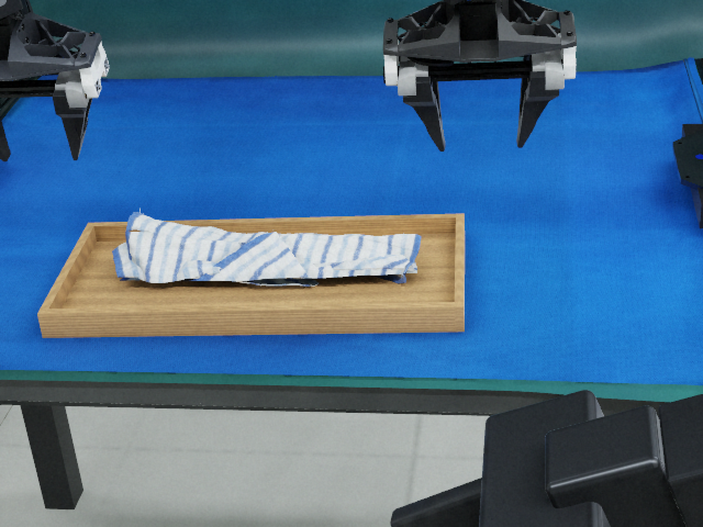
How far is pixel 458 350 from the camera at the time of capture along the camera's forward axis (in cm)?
104.6

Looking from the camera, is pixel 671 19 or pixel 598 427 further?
pixel 671 19

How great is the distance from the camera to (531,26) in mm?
973

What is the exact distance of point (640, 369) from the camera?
3.295 feet

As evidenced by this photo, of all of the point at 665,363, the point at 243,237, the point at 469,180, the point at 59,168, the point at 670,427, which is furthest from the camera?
the point at 59,168

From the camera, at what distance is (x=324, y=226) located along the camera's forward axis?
47.79 inches

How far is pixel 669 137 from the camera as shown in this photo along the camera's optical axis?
4.510 ft

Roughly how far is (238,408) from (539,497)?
63.4 cm

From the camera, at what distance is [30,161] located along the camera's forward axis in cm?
144.1

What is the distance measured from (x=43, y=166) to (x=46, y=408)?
2.037 feet

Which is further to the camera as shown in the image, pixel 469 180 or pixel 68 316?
pixel 469 180

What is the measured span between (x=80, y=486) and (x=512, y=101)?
1.018 m

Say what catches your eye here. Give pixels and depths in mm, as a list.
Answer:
- wooden tray wall [438,314]: 1062 mm

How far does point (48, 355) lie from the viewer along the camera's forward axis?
108.3cm

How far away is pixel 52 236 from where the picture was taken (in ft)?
4.186

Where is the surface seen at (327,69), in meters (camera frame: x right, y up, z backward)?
(-0.030, 0.249, -1.616)

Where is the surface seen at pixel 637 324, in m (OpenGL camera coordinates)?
(0.241, -0.051, -1.062)

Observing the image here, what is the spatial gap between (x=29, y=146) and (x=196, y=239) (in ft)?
1.385
